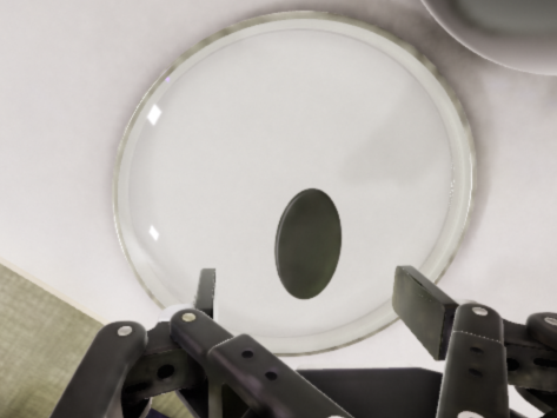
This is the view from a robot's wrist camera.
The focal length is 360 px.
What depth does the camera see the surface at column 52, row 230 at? 0.234 meters.
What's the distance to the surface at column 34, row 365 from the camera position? 0.788 meters.
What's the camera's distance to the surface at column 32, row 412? 0.835 meters.
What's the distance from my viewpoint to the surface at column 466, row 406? 0.076 meters.
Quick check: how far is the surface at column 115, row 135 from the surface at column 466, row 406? 0.218 meters.
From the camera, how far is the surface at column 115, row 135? 0.218 meters.
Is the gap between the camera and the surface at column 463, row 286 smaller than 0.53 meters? Yep.
